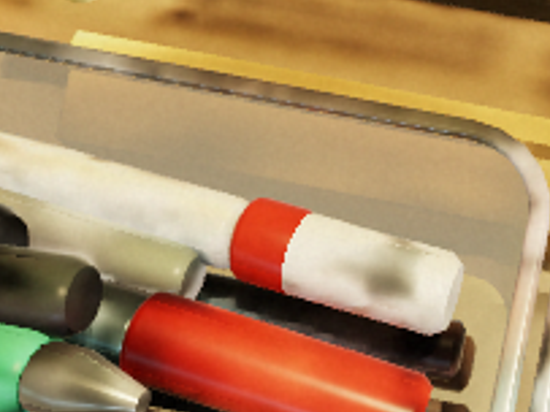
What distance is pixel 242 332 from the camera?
4.06 inches

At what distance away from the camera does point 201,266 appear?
4.44 inches

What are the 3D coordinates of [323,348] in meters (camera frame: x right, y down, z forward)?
(0.006, 0.016, 0.102)

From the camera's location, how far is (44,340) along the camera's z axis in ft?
0.33

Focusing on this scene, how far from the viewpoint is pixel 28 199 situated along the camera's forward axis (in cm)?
11.6

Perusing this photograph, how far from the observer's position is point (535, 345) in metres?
0.13

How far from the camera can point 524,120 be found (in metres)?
0.12

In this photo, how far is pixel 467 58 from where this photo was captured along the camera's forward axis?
134 mm

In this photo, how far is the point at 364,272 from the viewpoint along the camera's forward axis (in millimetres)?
101

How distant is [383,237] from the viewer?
0.342 ft
